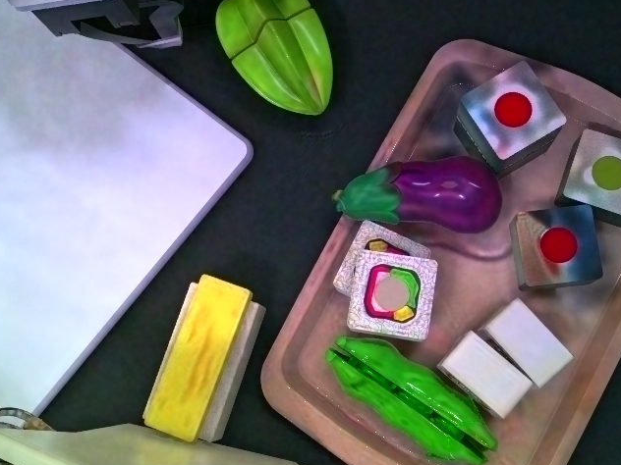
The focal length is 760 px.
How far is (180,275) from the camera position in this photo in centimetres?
40.3

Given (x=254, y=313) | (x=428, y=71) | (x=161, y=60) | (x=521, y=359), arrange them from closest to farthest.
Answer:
(x=521, y=359), (x=254, y=313), (x=428, y=71), (x=161, y=60)

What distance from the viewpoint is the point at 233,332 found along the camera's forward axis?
36.0 centimetres

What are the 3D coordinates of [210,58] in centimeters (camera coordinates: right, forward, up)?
(-5.5, 42.6, 9.7)

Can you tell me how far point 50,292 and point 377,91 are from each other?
20.3cm

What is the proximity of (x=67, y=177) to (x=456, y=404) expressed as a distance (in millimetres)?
235

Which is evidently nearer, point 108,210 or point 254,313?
point 254,313

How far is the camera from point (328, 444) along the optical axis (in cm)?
36.6

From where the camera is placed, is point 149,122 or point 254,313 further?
point 149,122

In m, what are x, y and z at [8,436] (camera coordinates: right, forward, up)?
(-0.112, 0.285, -0.076)

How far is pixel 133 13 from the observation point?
301 mm

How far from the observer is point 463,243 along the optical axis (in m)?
0.388

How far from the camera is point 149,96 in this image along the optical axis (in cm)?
41.8

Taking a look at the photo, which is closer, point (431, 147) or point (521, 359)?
point (521, 359)

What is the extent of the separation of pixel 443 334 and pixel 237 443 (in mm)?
117

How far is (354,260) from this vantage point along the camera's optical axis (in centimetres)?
37.1

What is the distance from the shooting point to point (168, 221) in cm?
40.3

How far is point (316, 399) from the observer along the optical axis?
0.375m

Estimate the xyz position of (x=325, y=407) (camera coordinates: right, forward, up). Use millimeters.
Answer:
(8, 374, -86)

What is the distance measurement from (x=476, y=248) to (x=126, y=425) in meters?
0.195

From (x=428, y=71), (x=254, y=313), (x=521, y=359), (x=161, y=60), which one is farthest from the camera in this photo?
(x=161, y=60)

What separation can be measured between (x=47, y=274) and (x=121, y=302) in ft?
0.142

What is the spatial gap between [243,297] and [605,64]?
228 mm
